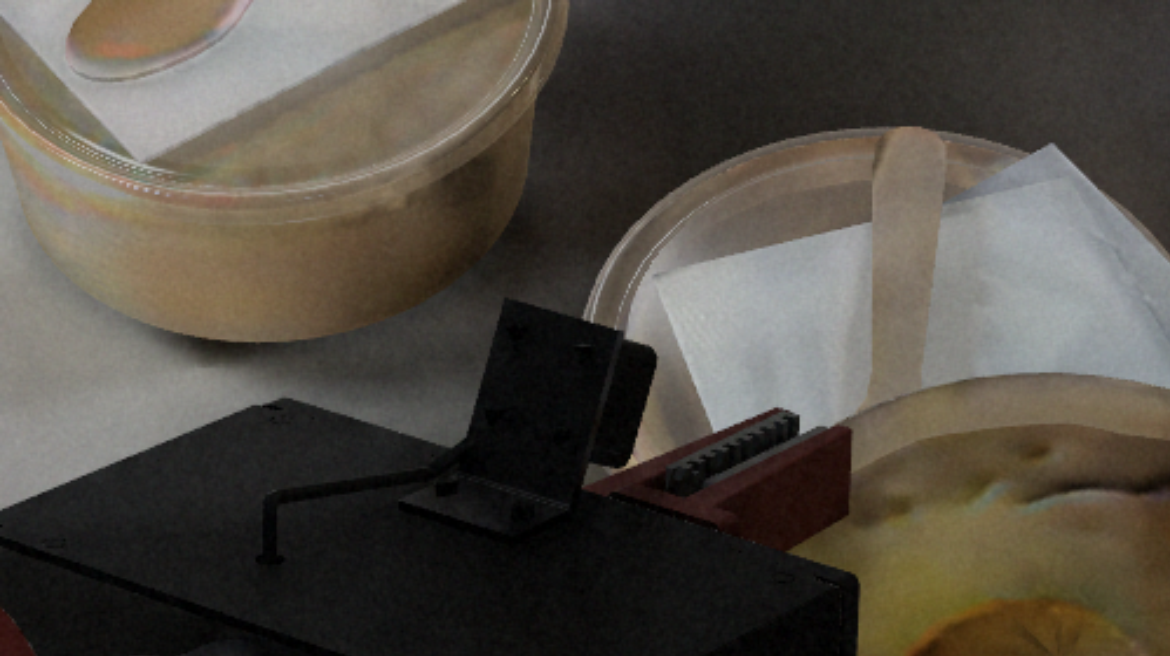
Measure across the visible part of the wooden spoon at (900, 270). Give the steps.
Physical size ≈ 1.4 cm
Endpoints: (872, 269), (932, 273)
Apparent size = √((932 - 872)² + (273 - 269)²) = 60 px
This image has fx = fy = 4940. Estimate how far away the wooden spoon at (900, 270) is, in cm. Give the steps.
Distance from the camera = focal length · physical size / apparent size = 4940 · 1.4 / 60 = 115.3 cm
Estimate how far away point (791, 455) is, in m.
0.979
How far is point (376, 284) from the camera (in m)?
1.186
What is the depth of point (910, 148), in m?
1.151
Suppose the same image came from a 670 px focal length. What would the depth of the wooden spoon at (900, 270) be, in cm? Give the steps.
Distance from the camera = focal length · physical size / apparent size = 670 · 1.4 / 60 = 15.6 cm
